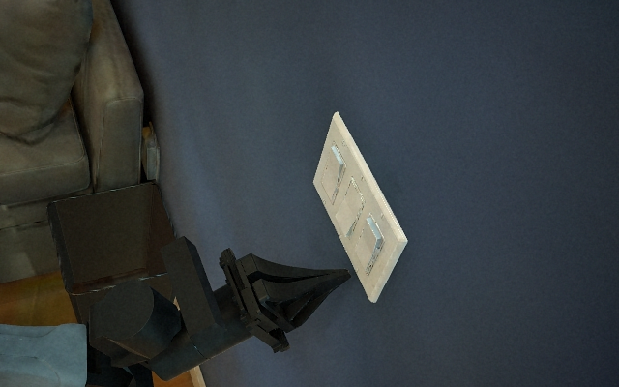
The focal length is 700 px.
how far apart the wall light switch at (x=391, y=240) and the switch paddle at (x=334, y=156)
Answer in a sentence. -> It's about 12 centimeters.
From where this photo was taken, how far away is the switch paddle at (x=334, y=156)? Answer in a sentence. -> It's 72 centimeters away.
How far does the surface at (x=71, y=17) sit from the surface at (x=23, y=81)? Tell me briefly. -> Roughly 17 centimeters in a straight line.
Note to self: check how much farther the surface at (x=23, y=81) is from the camera than the wall light switch at (x=391, y=240). Tell me briefly. -> Around 87 centimeters deeper.
If I'm looking through this camera, how far away is the surface at (x=129, y=343)? Tell me briefly. -> Roughly 61 centimeters.
is the camera less than 300 centimeters away from the surface at (x=71, y=17)
True or false? -> True.
Depth estimate for the surface at (x=123, y=188), please. Tell me briefly. -> 169 centimeters, roughly.
Camera-to-surface at (x=359, y=169) range? Answer in a sentence. -> Its depth is about 68 centimeters.
